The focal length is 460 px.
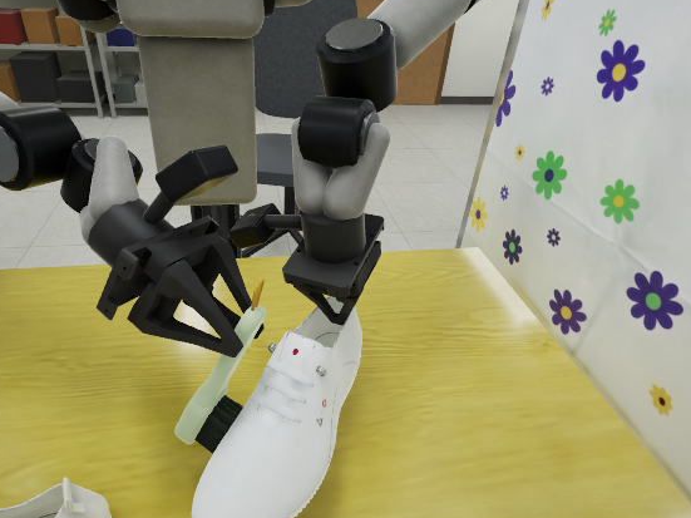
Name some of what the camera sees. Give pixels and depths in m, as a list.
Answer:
- light green shoe brush (210, 428): 0.380 m
- white shoe (286, 432): 0.369 m

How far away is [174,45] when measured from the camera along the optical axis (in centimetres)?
64.6

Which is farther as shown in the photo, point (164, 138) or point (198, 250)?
point (164, 138)

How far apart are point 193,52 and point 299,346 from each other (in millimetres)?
492

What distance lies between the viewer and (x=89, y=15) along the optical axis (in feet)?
2.07

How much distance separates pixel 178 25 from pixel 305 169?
38.8cm

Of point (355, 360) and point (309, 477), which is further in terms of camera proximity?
point (355, 360)

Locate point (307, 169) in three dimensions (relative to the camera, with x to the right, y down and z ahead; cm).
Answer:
(-3.2, -7.4, 38.0)

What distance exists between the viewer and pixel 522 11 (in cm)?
77.2

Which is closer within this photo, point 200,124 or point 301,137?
point 301,137

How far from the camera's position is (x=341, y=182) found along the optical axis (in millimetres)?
370

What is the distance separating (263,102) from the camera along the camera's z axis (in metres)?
2.03

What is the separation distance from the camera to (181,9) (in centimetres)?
59.8

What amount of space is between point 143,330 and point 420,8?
0.35 m

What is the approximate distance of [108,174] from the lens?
34.9 centimetres

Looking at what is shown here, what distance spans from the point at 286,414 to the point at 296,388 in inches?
0.99

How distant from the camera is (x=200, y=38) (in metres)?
0.65

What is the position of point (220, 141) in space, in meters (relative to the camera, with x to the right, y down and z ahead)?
(-0.207, -0.194, 0.737)
